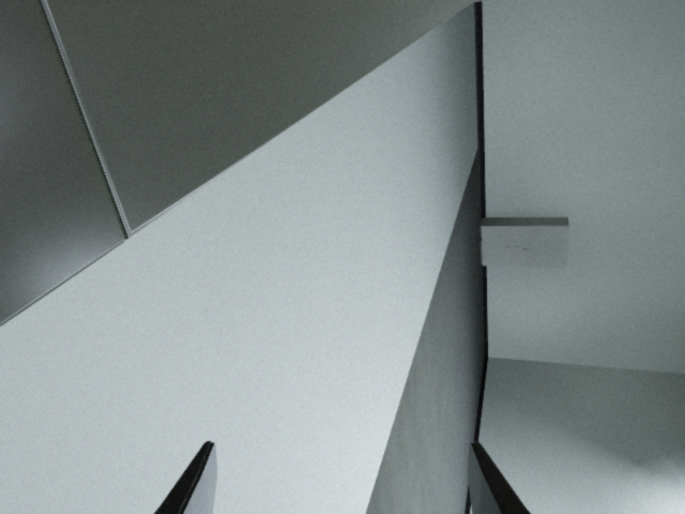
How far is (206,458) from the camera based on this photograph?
0.14 m

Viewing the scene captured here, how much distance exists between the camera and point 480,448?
0.481 ft

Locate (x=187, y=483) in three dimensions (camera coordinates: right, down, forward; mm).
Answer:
(-40, 58, 133)

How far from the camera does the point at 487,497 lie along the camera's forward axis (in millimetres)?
133

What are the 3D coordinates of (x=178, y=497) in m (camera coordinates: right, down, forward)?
(-0.041, 0.059, 0.128)

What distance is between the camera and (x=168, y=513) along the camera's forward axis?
123mm

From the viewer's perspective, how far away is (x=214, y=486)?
0.492 ft

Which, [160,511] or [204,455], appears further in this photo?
[204,455]

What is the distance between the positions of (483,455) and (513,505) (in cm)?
1.9

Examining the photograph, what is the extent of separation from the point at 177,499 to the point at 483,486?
0.257 feet

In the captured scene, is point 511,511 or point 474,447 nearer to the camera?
point 511,511

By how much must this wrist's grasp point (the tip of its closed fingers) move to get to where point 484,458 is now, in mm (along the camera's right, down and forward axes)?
(39, -4, -10)

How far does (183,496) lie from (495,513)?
0.253 feet

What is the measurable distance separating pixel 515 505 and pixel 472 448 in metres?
0.02

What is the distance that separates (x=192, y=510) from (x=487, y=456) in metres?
0.08

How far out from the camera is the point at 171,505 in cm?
12.5

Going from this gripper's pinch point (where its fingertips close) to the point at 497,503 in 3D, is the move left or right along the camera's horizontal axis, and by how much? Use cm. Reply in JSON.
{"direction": "right", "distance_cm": 3.8}

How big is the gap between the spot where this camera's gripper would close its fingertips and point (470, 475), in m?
0.04

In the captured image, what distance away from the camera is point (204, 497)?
0.14 metres

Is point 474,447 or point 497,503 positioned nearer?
point 497,503

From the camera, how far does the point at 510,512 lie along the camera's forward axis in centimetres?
12.3

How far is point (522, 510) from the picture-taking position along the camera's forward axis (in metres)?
0.12

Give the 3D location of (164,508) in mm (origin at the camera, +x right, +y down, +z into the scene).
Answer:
(-43, 60, 124)
